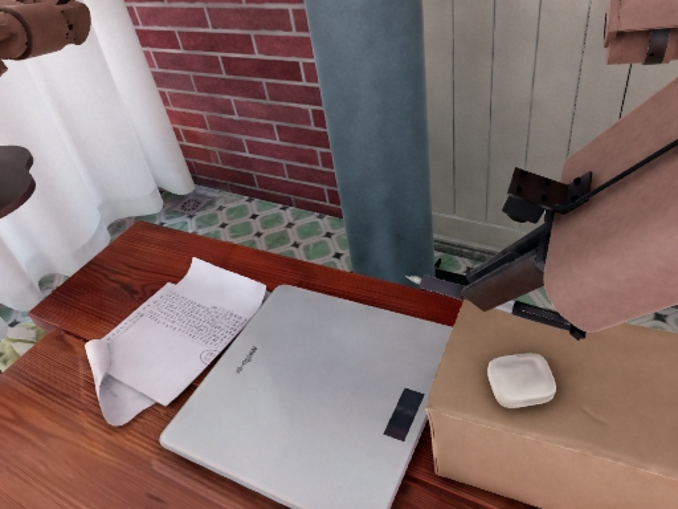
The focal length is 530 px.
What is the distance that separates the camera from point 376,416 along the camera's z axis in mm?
553

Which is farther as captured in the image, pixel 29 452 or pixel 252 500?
pixel 29 452

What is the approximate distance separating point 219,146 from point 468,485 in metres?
1.509

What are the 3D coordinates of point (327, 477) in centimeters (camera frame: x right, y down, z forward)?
(-1.1, 21.6, 51.1)

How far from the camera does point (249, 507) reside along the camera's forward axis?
526mm

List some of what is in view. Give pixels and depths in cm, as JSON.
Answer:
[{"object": "flat weighing scale", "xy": [305, 428], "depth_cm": 55.6}, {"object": "white paper sheets", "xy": [158, 371], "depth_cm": 66.9}, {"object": "small white rounded case", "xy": [510, 386], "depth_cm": 42.5}]

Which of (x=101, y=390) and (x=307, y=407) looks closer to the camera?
(x=307, y=407)

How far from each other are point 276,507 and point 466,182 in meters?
1.017

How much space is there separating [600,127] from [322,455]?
3.034 feet

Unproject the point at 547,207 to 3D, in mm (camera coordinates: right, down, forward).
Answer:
(127, -29, 321)

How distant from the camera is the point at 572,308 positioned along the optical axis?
28.8cm

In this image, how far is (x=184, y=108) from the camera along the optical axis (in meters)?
1.755

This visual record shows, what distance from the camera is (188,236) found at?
35.23 inches

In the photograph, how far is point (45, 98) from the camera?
138.1 cm

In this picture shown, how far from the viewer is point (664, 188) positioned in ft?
0.838

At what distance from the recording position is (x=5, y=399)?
67.6 centimetres

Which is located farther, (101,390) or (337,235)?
(337,235)

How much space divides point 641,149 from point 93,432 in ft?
2.040
